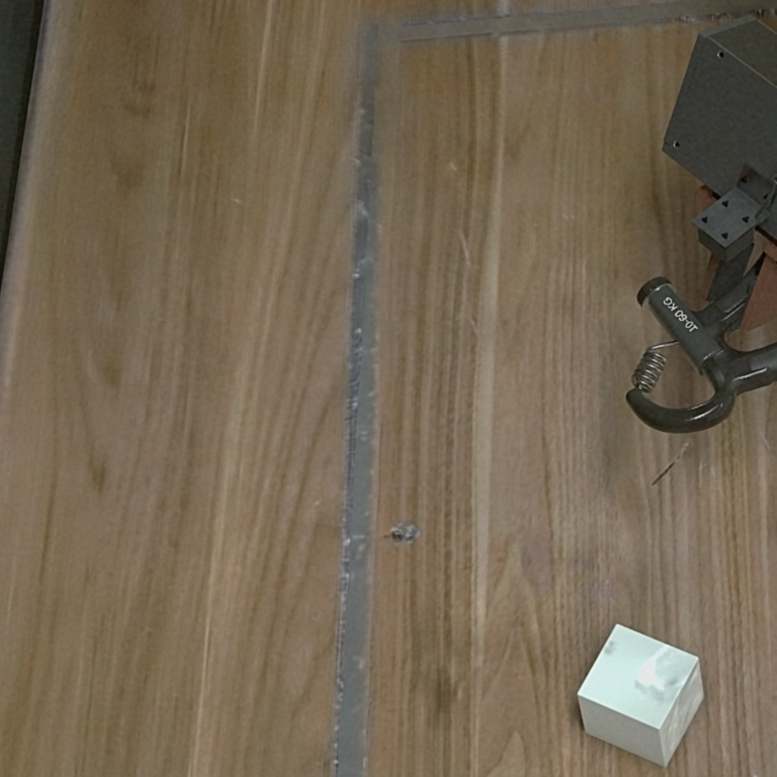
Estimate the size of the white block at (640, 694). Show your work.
Physical span ≈ 7.1 cm
Opposite edges: (618, 746), (663, 642)
Span in pixels = √((663 - 618)² + (746 - 642)²) = 113 px
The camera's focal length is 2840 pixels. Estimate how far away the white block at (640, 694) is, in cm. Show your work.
Depth = focal length · physical span / span in pixels = 2840 · 7.1 / 113 = 178.4 cm
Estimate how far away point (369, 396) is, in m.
1.87
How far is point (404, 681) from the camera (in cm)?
174.6
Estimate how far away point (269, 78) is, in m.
2.03
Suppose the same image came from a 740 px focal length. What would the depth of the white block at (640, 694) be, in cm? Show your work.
Depth = focal length · physical span / span in pixels = 740 · 7.1 / 113 = 46.5 cm
